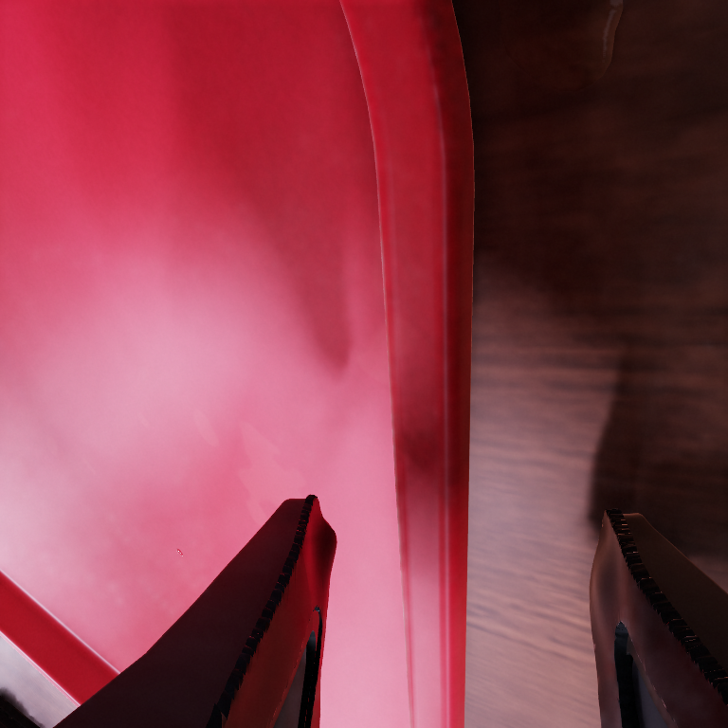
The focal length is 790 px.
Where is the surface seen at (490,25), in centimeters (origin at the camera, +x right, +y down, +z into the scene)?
(1.2, -3.2, 7.5)

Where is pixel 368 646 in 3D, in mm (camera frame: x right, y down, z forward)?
(1, 54, 151)

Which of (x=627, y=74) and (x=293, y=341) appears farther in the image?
(x=293, y=341)

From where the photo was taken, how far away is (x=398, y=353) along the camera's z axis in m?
0.074

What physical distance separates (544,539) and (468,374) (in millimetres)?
44

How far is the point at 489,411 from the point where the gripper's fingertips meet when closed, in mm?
18

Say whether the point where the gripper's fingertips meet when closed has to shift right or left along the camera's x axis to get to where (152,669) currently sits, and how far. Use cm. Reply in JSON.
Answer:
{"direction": "left", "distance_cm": 2.7}

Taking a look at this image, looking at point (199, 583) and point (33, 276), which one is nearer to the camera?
point (33, 276)

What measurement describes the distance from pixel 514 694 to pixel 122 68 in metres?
0.115

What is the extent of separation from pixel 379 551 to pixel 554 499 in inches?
1.50

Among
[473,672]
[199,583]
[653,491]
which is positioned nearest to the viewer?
[653,491]

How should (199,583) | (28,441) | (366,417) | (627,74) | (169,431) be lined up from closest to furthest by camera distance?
(627,74) < (366,417) < (169,431) < (199,583) < (28,441)

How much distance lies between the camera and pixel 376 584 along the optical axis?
137 mm

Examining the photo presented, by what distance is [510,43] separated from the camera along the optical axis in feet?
0.244

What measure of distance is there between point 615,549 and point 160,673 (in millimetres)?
48

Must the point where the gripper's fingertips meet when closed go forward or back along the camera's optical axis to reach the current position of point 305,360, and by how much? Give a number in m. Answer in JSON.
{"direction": "forward", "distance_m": 0.020}

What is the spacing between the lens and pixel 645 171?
0.072m

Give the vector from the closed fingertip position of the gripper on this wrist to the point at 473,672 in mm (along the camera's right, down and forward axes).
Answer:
(8, 32, 42)

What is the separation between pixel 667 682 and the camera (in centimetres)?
6.5

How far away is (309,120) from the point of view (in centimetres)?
9.1

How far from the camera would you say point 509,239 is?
0.282 feet

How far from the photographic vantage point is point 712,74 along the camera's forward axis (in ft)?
0.212

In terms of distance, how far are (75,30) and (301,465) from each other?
0.074m

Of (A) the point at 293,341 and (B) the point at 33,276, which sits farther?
(B) the point at 33,276

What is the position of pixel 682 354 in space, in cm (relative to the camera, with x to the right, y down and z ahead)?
(3.2, -0.1, 8.0)

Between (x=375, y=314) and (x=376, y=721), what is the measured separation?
0.344 ft

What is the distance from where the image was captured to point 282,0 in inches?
3.34
